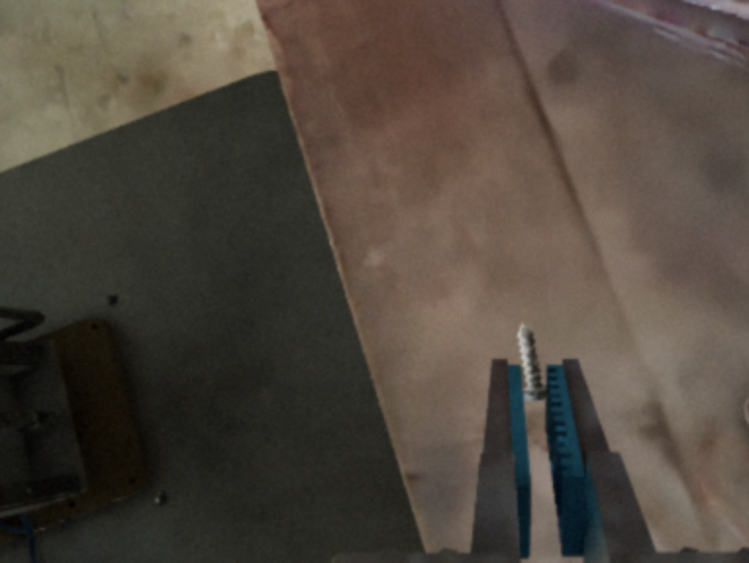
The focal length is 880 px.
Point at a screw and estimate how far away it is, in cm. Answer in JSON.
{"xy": [538, 395], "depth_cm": 19.8}
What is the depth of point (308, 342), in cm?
83.8
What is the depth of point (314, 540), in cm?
79.6
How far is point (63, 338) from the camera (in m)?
0.848
